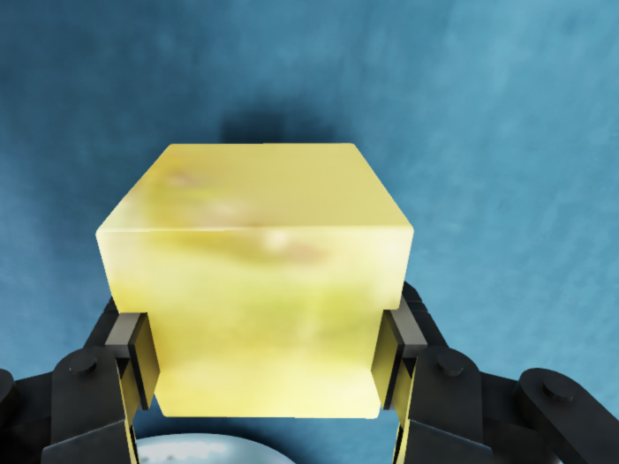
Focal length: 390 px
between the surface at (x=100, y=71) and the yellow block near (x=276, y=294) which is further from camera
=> the surface at (x=100, y=71)
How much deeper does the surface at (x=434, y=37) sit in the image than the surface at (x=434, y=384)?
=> 7.6 centimetres
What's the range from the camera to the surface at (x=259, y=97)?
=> 15.6 centimetres
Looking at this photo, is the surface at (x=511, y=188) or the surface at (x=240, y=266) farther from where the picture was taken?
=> the surface at (x=511, y=188)
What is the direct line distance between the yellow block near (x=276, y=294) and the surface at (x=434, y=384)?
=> 3.8 centimetres
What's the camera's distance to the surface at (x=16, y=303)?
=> 19.0 centimetres
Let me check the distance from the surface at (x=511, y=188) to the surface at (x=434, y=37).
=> 7.6 centimetres
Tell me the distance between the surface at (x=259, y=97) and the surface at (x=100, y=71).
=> 6.2 centimetres
